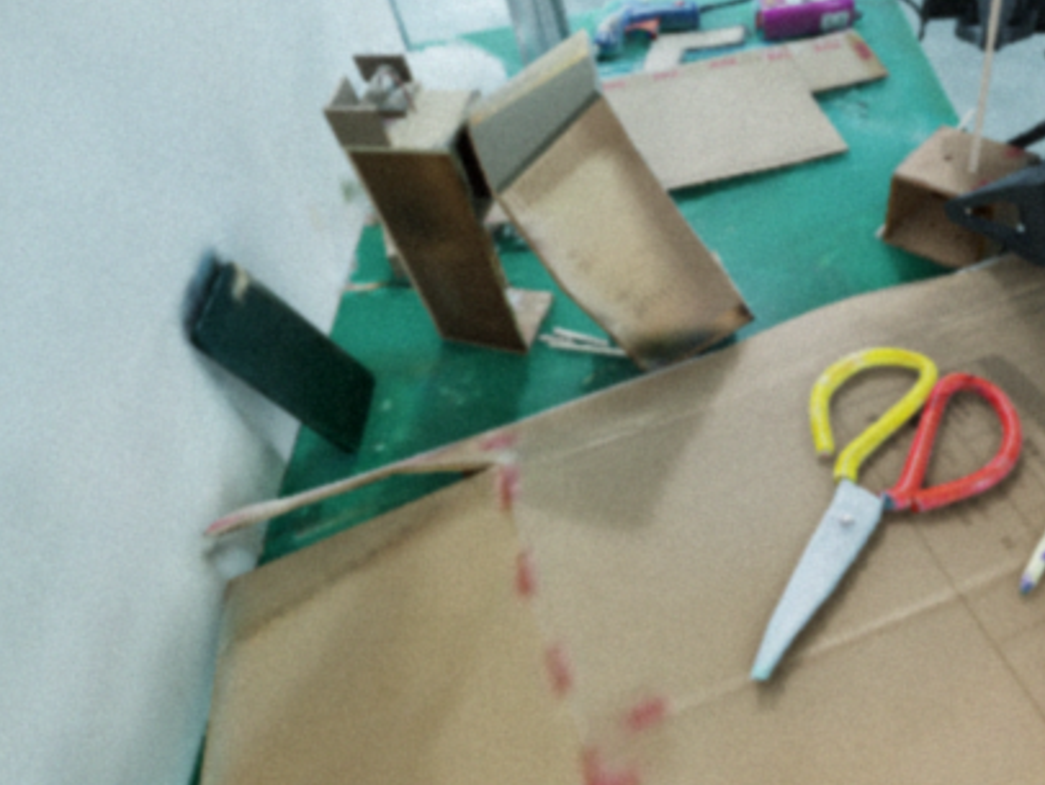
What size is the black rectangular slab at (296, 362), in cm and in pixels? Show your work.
Real span ≈ 15.2 cm
Edge pixels: (206, 298), (368, 413)
Apparent span = √((368 − 206)² + (413 − 298)²) = 199 px
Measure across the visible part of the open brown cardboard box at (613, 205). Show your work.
Real span ≈ 8.9 cm
Edge pixels: (535, 252), (658, 179)
Apparent span = √((658 − 535)² + (252 − 179)²) = 143 px
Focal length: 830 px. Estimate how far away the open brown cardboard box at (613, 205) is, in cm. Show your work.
Distance from the camera = focal length × real span ÷ apparent span = 830 × 8.9 ÷ 143 = 51.7 cm
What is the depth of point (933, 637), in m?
0.417
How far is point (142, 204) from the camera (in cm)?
51.0
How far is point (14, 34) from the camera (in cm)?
42.8
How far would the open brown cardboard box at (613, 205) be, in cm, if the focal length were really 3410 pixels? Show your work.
Distance from the camera = focal length × real span ÷ apparent span = 3410 × 8.9 ÷ 143 = 212.2 cm
